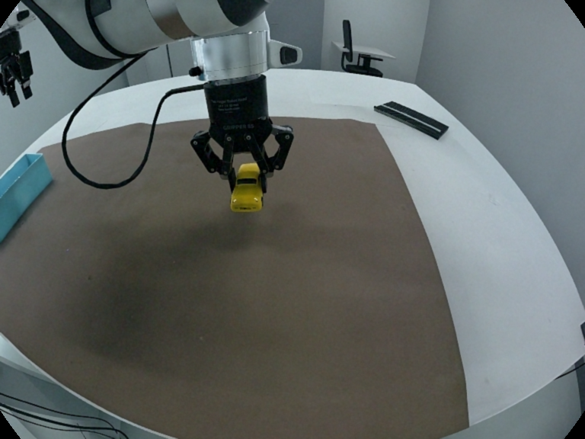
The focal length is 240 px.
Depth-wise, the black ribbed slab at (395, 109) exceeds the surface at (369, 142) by 18 cm.
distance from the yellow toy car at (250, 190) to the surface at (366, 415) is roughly 33 cm
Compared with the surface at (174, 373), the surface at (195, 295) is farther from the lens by 8 cm.
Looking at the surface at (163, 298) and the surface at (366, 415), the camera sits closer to the surface at (366, 415).
